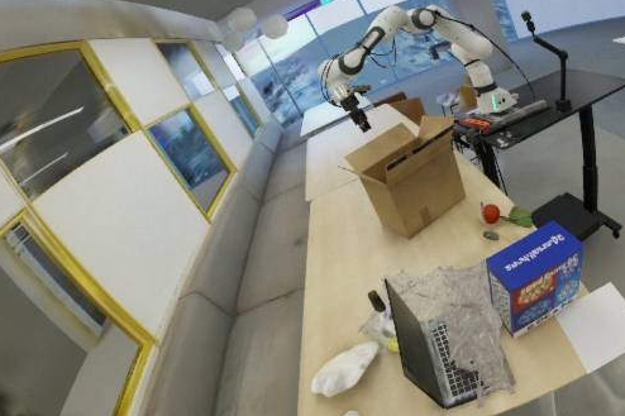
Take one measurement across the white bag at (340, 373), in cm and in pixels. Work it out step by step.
Real span ≈ 22.5 cm
Endpoints: (312, 392), (378, 348)
Span in the image = √((378 - 312)² + (392 - 348)²) = 79 px
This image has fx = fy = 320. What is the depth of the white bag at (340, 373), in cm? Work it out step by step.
Depth = focal length · real span / span in the image = 320 · 22.5 / 79 = 91.1 cm
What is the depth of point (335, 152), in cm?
244.7
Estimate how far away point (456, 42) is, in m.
1.151
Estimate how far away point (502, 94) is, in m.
1.278
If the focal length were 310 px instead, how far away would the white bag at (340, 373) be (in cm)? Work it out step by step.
Depth = focal length · real span / span in the image = 310 · 22.5 / 79 = 88.3 cm
